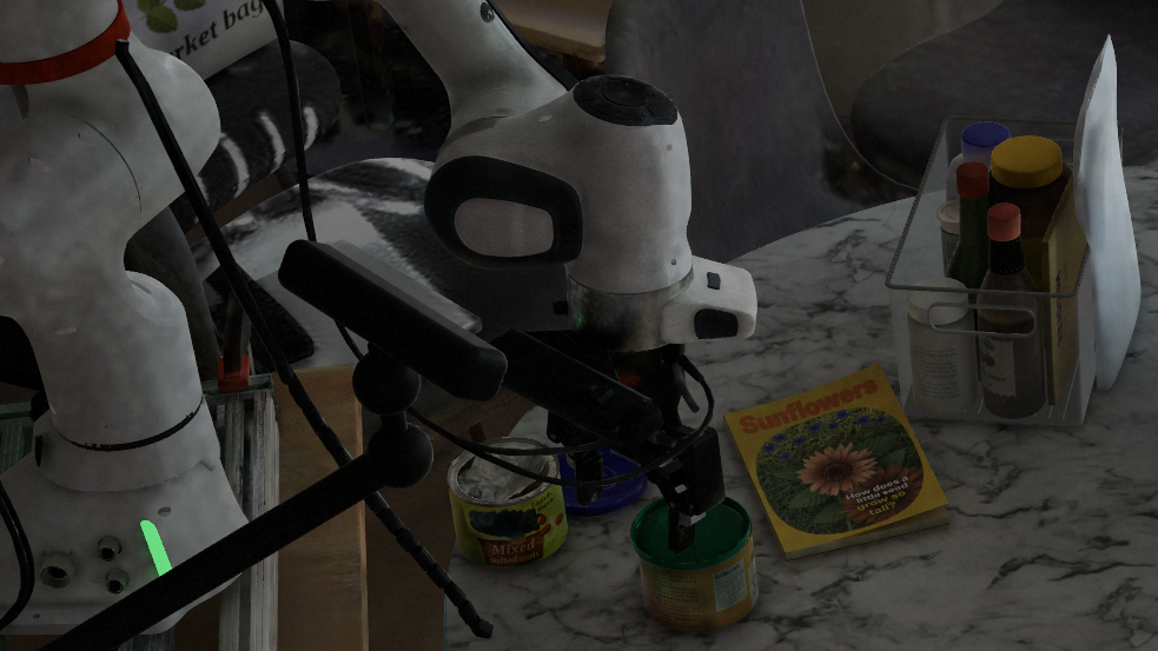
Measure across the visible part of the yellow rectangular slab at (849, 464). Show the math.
Physical size ≈ 13.1 cm
Edge pixels: (756, 496), (918, 441)
Size in the image = √((918 - 756)² + (496 - 441)²) = 171 px
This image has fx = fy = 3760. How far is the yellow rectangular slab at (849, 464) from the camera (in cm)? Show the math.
Distance = focal length × physical size / size in the image = 3760 × 13.1 / 171 = 288.0 cm
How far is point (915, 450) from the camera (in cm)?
284.5
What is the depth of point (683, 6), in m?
3.453
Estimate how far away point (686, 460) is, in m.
2.592
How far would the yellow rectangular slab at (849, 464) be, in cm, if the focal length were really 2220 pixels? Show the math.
Distance = focal length × physical size / size in the image = 2220 × 13.1 / 171 = 170.1 cm
